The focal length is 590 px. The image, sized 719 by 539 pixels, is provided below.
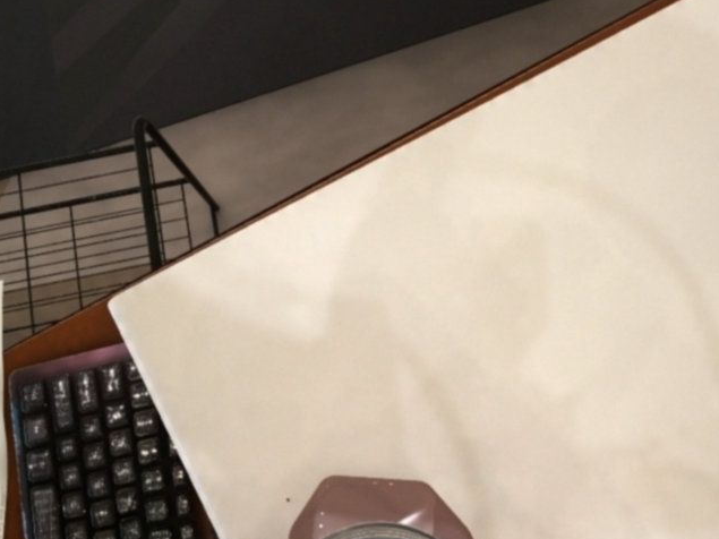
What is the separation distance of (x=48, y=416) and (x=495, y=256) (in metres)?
0.338

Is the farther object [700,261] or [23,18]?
[23,18]

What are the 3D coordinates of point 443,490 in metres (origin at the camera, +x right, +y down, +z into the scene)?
(0.030, 0.080, 0.211)

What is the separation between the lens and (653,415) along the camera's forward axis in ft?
0.706

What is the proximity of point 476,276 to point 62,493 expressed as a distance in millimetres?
332

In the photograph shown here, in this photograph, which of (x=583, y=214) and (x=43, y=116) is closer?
(x=583, y=214)

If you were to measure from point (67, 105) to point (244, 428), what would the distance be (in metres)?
1.337

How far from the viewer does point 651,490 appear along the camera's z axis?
0.209 metres

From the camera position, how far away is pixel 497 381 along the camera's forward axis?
0.220 meters

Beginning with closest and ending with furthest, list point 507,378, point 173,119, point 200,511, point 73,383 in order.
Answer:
1. point 507,378
2. point 200,511
3. point 73,383
4. point 173,119

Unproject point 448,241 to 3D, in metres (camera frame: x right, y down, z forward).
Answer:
(0.035, -0.011, 0.232)

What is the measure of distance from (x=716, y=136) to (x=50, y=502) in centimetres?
43.6

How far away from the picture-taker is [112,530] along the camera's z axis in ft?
1.266

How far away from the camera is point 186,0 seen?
1.381 meters

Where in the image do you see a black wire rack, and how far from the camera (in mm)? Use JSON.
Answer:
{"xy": [139, 122], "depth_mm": 847}

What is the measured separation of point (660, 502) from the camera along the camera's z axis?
0.208 metres

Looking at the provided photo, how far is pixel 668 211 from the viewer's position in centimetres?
23.2

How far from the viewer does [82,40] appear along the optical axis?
1.366 metres
